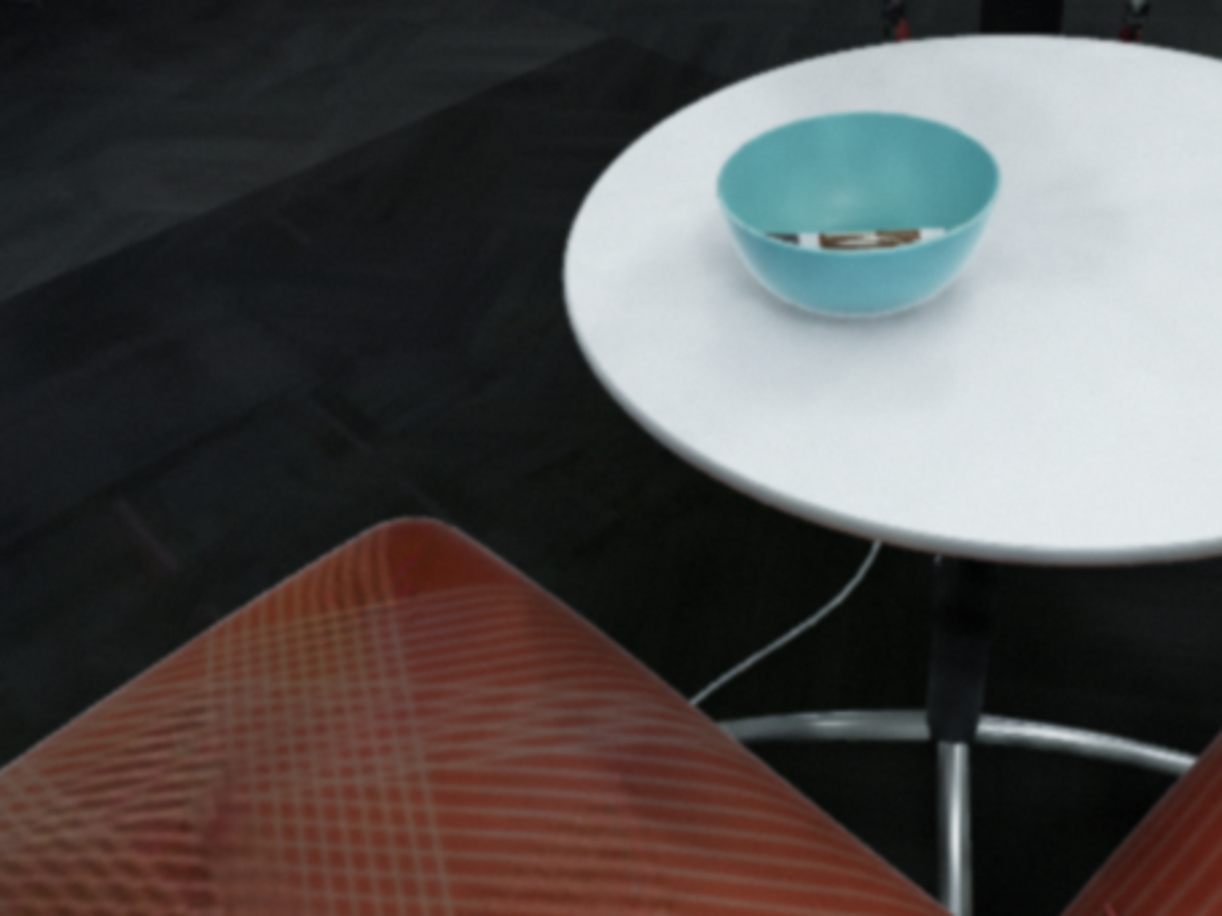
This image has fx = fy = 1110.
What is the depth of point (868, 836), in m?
1.169
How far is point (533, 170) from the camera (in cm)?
233.0
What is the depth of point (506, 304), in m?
1.965
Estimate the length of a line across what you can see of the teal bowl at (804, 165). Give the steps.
Physical span: about 15.5 cm
Edge pixels: (723, 213), (993, 213)
Span in pixels = 993 - 723 = 270 px
